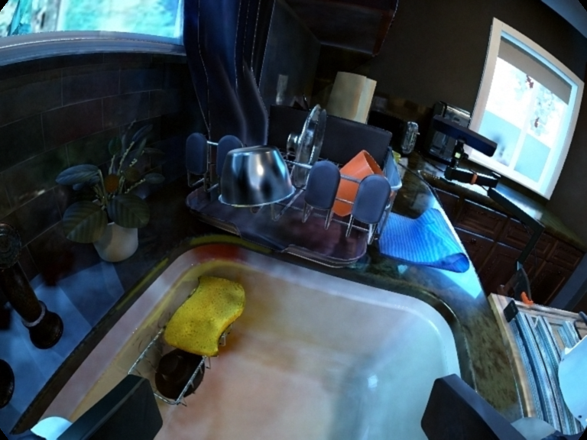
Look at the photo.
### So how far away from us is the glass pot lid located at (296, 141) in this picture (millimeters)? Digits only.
408

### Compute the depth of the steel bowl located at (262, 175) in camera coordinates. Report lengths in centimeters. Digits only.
24.4

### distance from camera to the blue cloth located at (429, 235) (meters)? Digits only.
0.424

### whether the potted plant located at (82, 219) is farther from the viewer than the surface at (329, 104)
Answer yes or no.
No.

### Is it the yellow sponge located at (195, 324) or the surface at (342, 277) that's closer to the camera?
yellow sponge located at (195, 324)

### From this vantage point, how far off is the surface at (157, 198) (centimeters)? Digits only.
40.8

